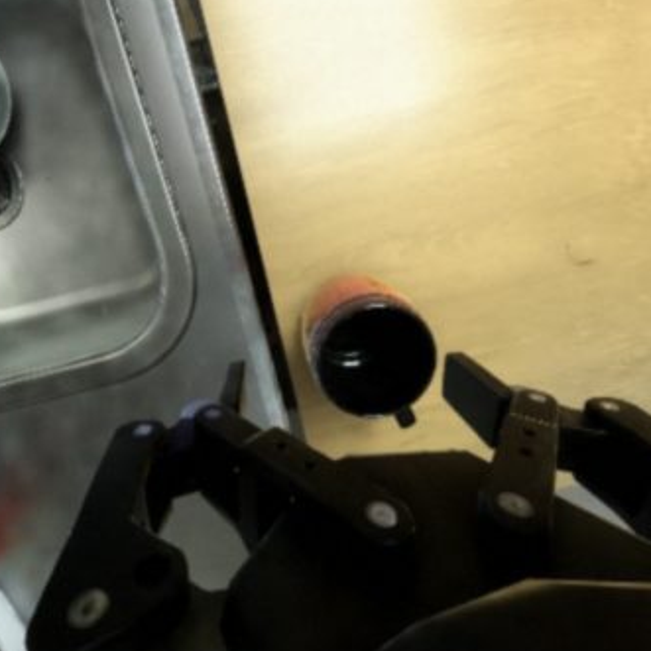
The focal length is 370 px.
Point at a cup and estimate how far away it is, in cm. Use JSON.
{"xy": [374, 356], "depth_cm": 35.3}
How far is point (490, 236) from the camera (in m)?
0.35
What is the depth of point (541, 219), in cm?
34.6
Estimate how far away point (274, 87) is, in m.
0.30
